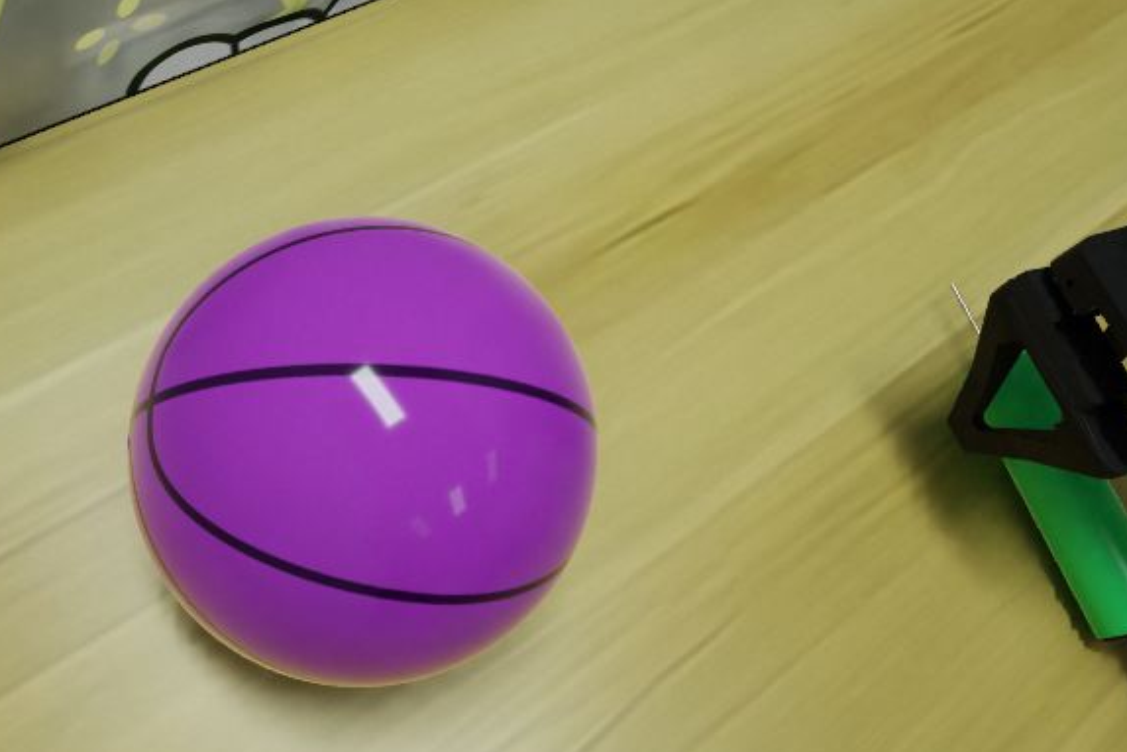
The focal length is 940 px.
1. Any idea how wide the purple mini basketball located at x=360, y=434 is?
Probably around 11.8 centimeters.
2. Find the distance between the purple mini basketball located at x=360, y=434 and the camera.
It's roughly 20.8 centimeters from the lens.
